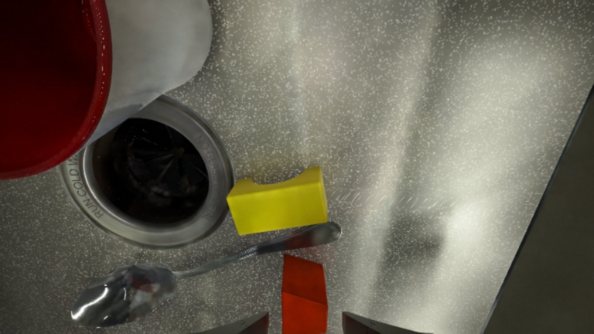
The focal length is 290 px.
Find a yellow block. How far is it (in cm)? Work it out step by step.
Location: (297, 204)
Edge pixels: (229, 210), (325, 193)
Apparent span = √((325 - 229)² + (210 - 193)²) = 97 px
Actual span ≈ 6.1 cm
Depth = focal length × actual span / apparent span = 290 × 6.1 / 97 = 18.2 cm
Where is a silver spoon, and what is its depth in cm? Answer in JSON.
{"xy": [143, 284], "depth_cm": 23.7}
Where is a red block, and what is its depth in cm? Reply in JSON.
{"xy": [298, 284], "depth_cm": 20.0}
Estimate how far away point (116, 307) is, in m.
0.23
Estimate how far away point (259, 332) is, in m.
0.17
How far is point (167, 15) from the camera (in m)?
0.10
